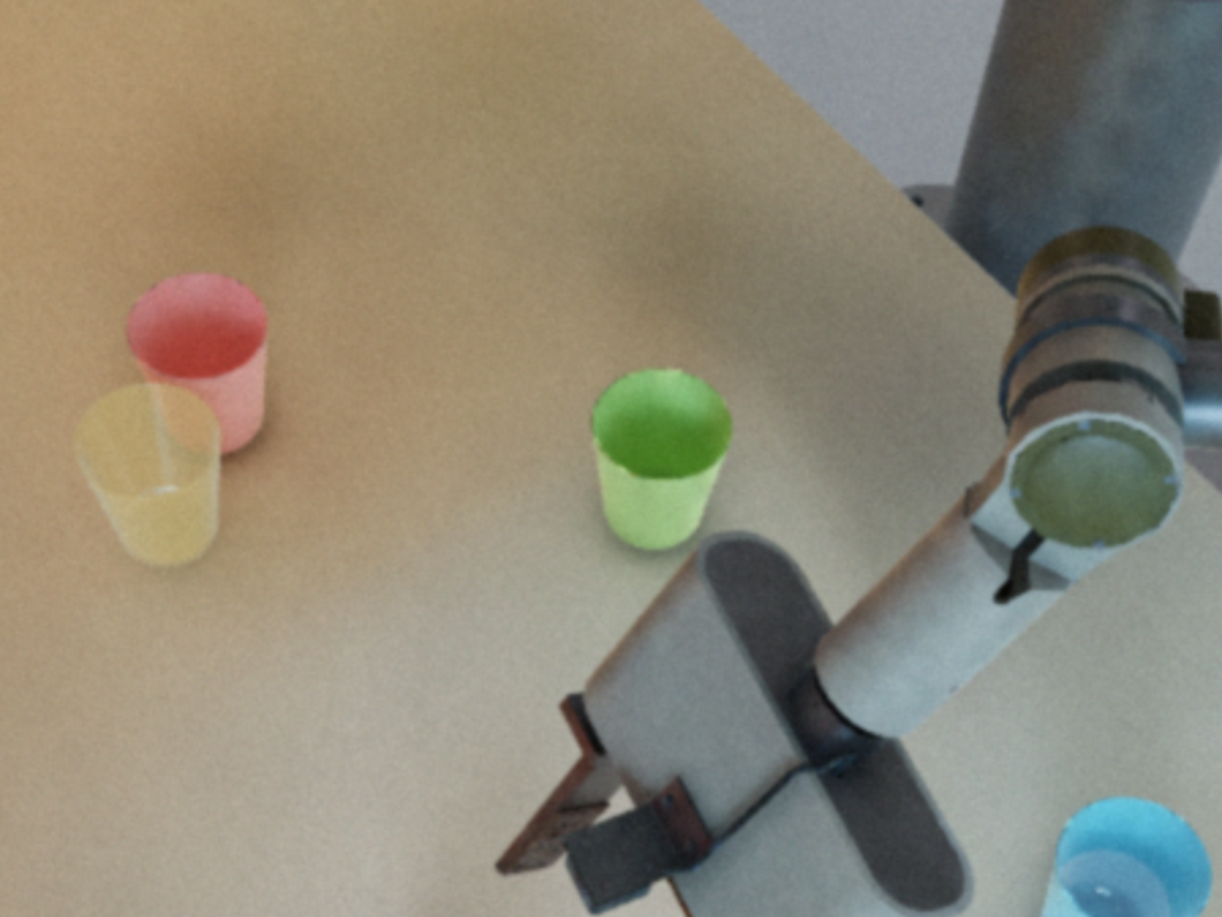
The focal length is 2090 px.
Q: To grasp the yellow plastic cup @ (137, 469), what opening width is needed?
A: Roughly 7.3 centimeters.
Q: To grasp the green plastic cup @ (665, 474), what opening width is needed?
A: Roughly 7.3 centimeters.
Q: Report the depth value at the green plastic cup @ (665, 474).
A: Roughly 118.7 centimeters.
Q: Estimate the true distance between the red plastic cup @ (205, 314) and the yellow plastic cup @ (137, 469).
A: Roughly 9.6 centimeters.
